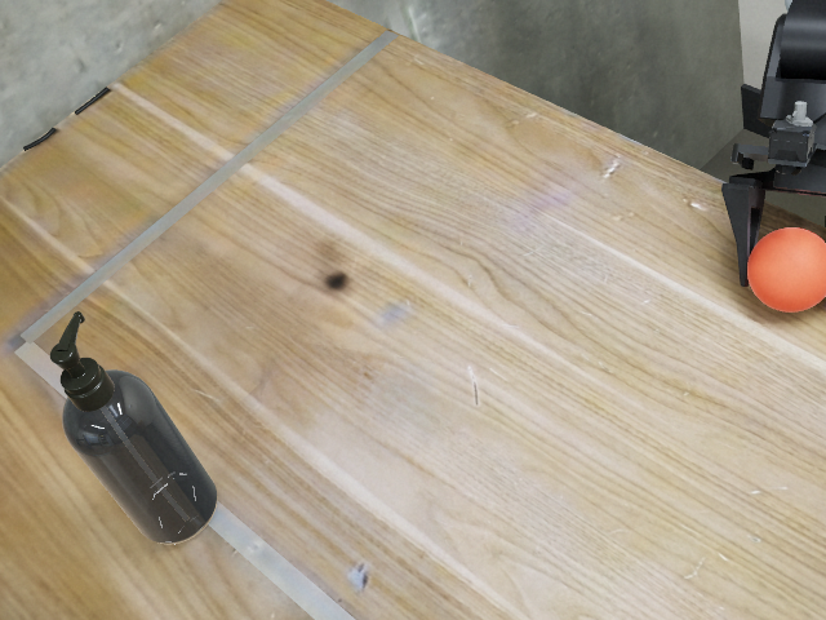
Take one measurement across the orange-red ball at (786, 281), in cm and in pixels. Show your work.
Real size ≈ 6.1 cm
Edges: (786, 227), (786, 312)
Size in pixels = 312 - 227 = 85 px
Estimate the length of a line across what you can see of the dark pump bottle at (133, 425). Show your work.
Real size ≈ 6.3 cm
Edges: (86, 463), (161, 403)
Size in pixels = √((161 - 86)² + (463 - 403)²) = 96 px
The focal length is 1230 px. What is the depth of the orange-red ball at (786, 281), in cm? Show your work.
Distance = focal length · real size / size in pixels = 1230 · 6.1 / 85 = 88.3 cm
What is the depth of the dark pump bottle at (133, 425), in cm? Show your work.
Distance = focal length · real size / size in pixels = 1230 · 6.3 / 96 = 80.7 cm
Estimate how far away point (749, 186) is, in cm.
88.4
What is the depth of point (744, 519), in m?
0.817
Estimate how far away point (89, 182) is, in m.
1.217
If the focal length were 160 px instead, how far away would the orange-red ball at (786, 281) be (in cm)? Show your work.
Distance = focal length · real size / size in pixels = 160 · 6.1 / 85 = 11.5 cm
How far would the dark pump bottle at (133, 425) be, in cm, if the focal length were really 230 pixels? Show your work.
Distance = focal length · real size / size in pixels = 230 · 6.3 / 96 = 15.1 cm
